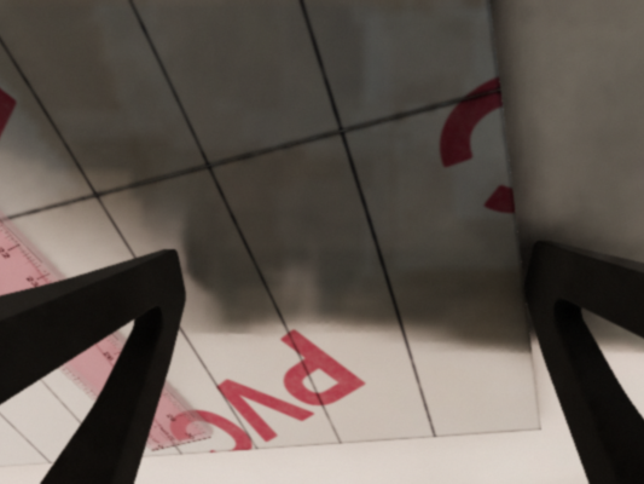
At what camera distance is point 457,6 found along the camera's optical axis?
0.247 feet

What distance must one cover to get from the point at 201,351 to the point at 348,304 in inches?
1.90

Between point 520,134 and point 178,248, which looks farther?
point 178,248

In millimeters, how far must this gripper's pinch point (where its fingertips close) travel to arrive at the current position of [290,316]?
24

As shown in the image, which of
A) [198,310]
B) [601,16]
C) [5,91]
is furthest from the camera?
[198,310]

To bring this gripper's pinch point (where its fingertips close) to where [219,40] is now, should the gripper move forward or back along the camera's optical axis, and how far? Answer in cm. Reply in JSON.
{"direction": "back", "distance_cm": 2.2}

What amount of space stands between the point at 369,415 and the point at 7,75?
12.4cm

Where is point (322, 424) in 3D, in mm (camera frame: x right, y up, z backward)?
(0, -57, -143)

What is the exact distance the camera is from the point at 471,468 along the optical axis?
5.98 inches

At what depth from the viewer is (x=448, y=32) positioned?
3.06 inches

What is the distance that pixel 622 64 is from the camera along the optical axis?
0.263 ft

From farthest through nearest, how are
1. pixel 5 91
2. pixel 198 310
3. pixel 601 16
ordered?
pixel 198 310 → pixel 5 91 → pixel 601 16

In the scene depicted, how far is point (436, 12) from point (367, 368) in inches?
3.52

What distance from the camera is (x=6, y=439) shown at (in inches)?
7.00

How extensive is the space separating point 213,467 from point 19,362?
13.9 centimetres

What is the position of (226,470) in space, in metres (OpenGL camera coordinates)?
(-0.036, -0.087, -0.175)

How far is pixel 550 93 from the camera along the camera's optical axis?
8.5 centimetres

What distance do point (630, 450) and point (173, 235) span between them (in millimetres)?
102

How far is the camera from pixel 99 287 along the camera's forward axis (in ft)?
0.24

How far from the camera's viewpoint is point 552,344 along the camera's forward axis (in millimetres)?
93

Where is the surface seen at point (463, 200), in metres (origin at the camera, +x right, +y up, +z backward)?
(0.030, 0.009, -0.094)

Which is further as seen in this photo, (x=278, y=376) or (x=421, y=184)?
(x=278, y=376)

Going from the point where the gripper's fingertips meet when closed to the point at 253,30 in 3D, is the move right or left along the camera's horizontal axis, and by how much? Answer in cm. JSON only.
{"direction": "left", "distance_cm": 2.0}

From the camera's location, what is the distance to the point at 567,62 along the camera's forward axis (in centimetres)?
8.2

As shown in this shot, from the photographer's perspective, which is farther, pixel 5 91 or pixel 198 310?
pixel 198 310

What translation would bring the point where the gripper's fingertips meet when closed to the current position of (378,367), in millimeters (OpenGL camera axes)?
(8, -28, -18)

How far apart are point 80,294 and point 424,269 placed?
0.229 ft
